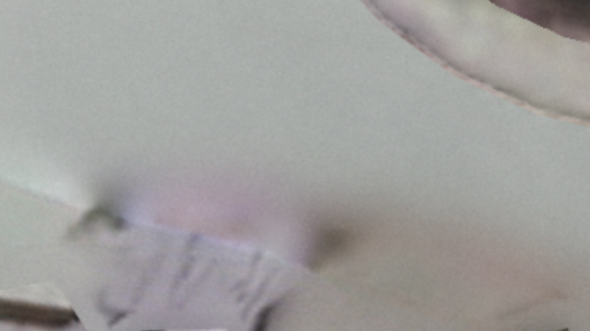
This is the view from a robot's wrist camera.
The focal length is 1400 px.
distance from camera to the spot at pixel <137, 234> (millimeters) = 449
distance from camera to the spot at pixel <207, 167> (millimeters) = 443
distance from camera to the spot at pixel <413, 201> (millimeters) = 439
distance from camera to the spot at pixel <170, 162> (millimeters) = 444
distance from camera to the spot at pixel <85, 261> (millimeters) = 452
